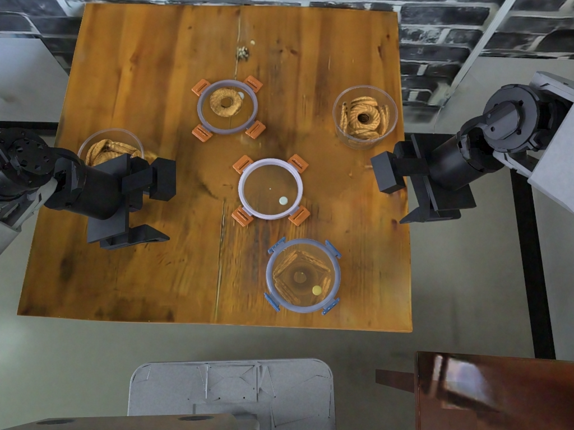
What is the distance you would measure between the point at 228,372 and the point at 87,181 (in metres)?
0.738

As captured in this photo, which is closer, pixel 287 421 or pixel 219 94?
pixel 219 94

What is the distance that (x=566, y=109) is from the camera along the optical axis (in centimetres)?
43.1

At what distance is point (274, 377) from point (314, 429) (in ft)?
0.493

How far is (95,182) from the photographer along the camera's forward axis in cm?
49.7

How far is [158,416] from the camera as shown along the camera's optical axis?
1.315 ft

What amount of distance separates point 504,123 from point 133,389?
1.012 m

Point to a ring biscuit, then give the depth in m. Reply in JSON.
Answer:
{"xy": [216, 103], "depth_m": 0.862}

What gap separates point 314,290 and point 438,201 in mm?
254

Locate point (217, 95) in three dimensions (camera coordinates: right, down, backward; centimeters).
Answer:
(-13.7, -23.5, -86.7)

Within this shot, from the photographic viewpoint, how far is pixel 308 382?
107.8 centimetres

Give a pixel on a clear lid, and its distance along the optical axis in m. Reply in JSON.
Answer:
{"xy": [309, 281], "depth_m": 0.699}

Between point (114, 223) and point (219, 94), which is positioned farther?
point (219, 94)

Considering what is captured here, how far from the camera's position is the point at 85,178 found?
477mm

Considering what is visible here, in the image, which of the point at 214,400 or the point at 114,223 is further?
the point at 214,400

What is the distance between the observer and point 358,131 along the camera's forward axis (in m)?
0.797

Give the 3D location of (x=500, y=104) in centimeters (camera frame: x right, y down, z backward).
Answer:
(21.1, -10.9, -43.5)

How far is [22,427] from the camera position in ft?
1.152

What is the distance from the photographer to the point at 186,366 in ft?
3.582
